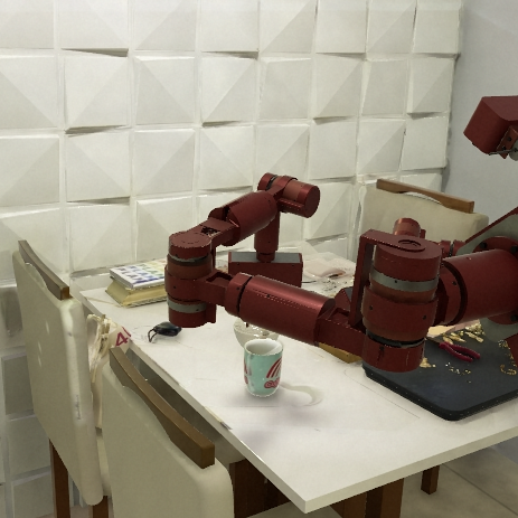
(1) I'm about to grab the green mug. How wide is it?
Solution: Approximately 0.08 m.
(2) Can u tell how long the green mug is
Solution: Approximately 0.12 m.
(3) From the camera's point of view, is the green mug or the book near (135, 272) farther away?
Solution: The book.
